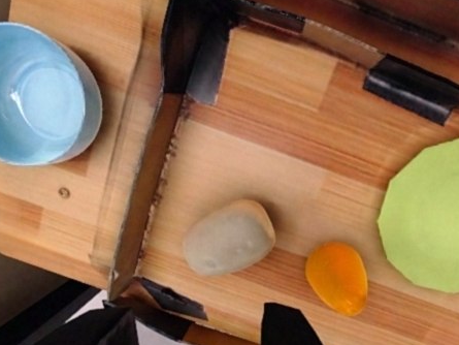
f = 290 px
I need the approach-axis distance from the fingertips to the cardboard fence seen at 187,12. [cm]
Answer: 10.1 cm
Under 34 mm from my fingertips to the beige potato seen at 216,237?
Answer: No
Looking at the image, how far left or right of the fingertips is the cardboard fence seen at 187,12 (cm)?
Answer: 1.8 cm to the left
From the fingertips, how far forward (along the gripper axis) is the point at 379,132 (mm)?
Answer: 103 mm
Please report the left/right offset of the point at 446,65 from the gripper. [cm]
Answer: 12.5 cm to the right
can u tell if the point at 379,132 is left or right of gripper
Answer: Right
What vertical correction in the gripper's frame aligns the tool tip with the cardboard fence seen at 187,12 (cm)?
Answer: 11.4 cm up
